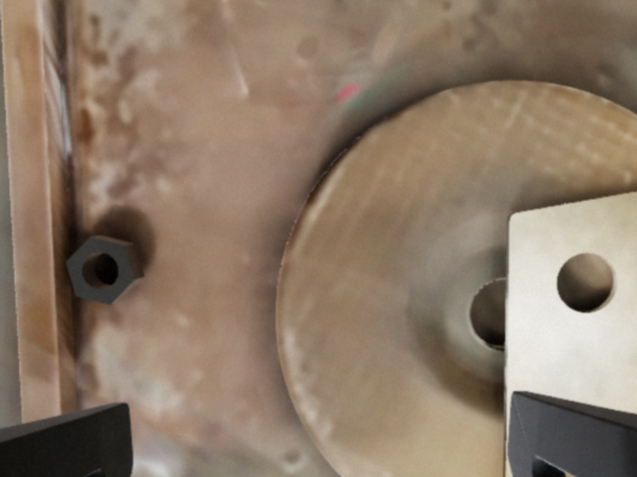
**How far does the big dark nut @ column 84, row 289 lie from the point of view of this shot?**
199 millimetres.

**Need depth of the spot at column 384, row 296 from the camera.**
194 millimetres.

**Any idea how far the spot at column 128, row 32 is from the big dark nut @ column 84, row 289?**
83 millimetres.

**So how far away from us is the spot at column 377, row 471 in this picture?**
197 millimetres.

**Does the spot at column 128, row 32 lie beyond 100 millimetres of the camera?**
Yes.

